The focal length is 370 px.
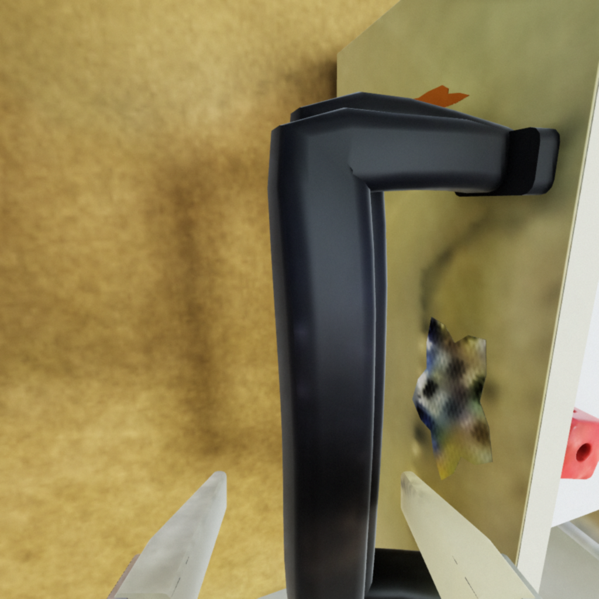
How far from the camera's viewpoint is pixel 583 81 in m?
0.104

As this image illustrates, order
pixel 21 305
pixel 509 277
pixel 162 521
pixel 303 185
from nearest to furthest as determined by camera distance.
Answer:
pixel 303 185 → pixel 509 277 → pixel 21 305 → pixel 162 521

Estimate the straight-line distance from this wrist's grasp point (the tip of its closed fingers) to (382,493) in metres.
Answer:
0.114

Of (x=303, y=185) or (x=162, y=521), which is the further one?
(x=162, y=521)

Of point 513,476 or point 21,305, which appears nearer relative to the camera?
point 513,476

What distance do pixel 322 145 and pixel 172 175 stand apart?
163 millimetres

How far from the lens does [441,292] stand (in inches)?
6.61

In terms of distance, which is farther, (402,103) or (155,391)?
(155,391)

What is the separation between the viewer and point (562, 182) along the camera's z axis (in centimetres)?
11.3

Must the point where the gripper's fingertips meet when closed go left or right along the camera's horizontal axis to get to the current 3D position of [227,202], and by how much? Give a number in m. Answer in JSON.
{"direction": "left", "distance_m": 0.054}

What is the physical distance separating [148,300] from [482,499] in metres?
0.215

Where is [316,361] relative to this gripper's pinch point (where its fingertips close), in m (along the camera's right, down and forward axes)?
(-0.001, -0.057, -0.037)

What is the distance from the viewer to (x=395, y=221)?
0.196 meters

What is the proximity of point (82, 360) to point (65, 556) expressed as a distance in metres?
0.150

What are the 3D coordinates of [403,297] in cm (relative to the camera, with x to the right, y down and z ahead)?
(5.5, -0.1, 19.6)

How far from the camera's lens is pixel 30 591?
26.6cm

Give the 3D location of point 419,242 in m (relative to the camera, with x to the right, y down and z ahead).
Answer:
(0.058, -0.027, 0.179)

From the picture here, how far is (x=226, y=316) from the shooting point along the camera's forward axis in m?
0.266

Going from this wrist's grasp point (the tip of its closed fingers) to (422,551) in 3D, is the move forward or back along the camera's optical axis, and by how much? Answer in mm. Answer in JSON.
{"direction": "back", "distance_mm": 28}

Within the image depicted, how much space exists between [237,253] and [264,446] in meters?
0.156

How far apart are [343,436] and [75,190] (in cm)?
20.7

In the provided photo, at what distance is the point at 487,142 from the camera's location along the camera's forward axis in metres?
0.115

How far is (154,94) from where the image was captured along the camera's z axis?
0.727 ft

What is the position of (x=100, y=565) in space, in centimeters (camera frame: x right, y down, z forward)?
(-14.9, 19.9, 27.9)

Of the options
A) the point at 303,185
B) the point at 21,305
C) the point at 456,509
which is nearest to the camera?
the point at 303,185

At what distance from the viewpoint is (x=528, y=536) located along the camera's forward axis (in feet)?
0.465

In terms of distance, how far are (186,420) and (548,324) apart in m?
0.238
